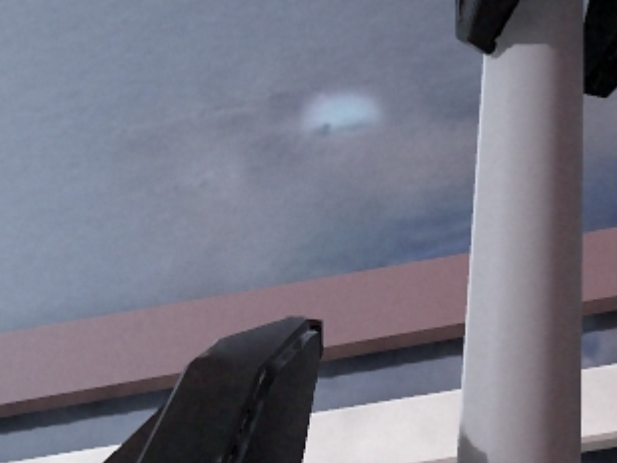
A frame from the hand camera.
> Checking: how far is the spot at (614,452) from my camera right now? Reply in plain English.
Roughly 8.1 inches from the viewpoint.
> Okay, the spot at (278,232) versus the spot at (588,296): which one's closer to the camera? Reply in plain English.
The spot at (588,296) is closest.
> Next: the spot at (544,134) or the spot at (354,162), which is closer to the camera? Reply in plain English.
The spot at (544,134) is nearer the lens.
